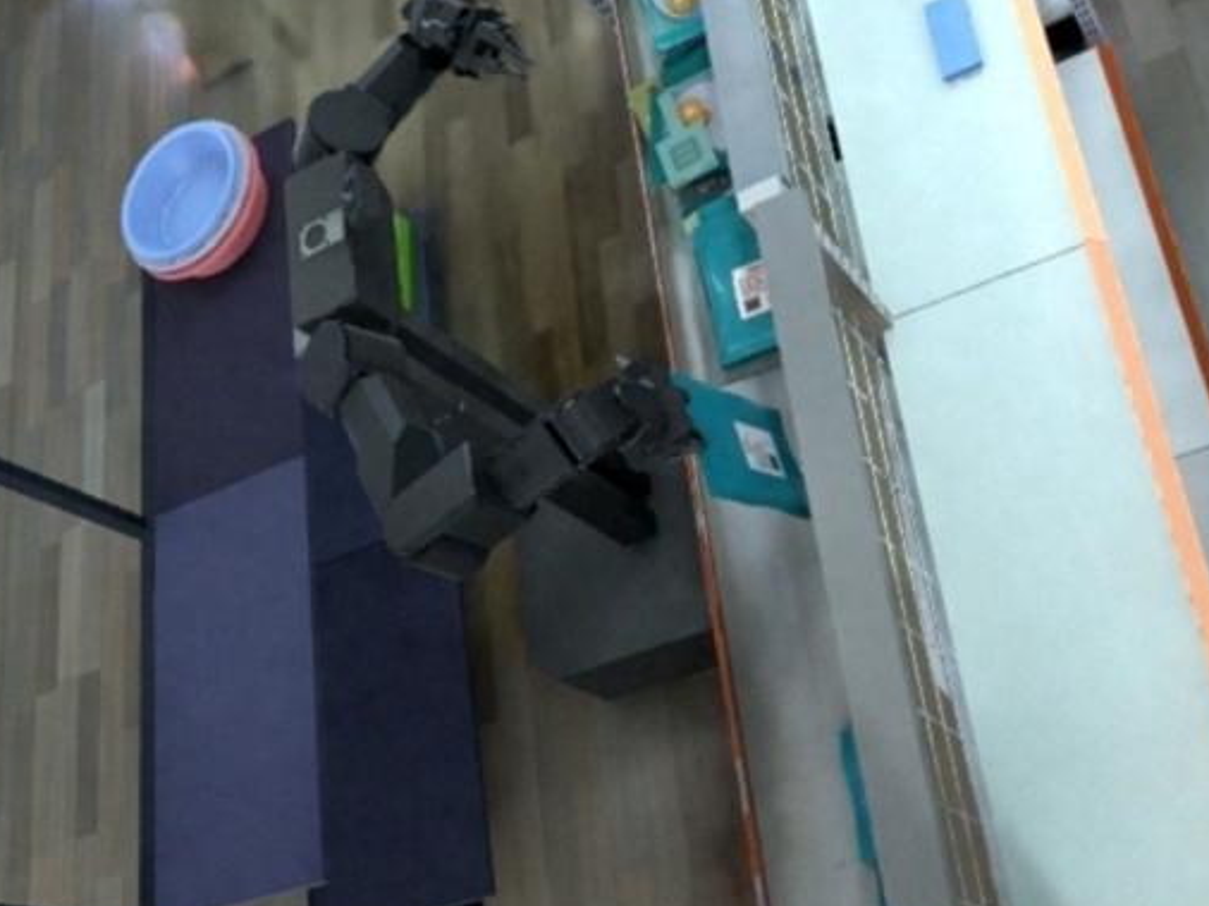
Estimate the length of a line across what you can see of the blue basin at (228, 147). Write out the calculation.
Real size ≈ 34.6 cm
Edge pixels: (146, 260), (214, 124)
Size in pixels = √((214 - 146)² + (260 - 124)²) = 152 px
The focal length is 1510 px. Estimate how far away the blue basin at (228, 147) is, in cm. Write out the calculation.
Distance from the camera = focal length × real size / size in pixels = 1510 × 34.6 / 152 = 343.7 cm
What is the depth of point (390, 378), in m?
2.039
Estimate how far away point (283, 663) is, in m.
3.032
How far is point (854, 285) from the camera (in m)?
2.031
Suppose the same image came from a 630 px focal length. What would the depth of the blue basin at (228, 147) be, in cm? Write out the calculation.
Distance from the camera = focal length × real size / size in pixels = 630 × 34.6 / 152 = 143.4 cm
